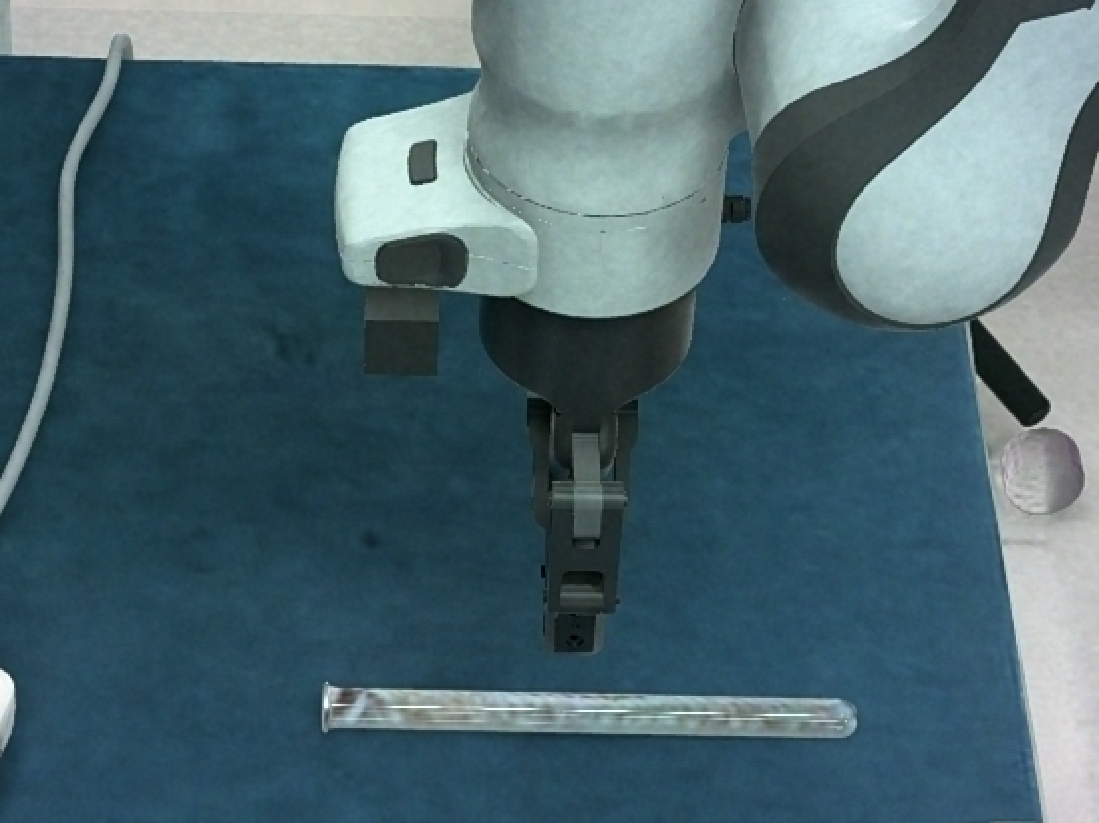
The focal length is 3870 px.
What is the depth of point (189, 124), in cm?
175.4
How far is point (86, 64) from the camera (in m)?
1.779
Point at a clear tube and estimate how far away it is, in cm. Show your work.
Position in the image: (336, 702)
Opposite edges: (322, 706), (858, 713)
Size in the image = sqrt((858 - 322)^2 + (713 - 706)^2) = 536 px
Physical size: about 20.9 cm
Distance from the camera = focal length * physical size / size in the image = 3870 * 20.9 / 536 = 150.9 cm
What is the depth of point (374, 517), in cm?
158.5
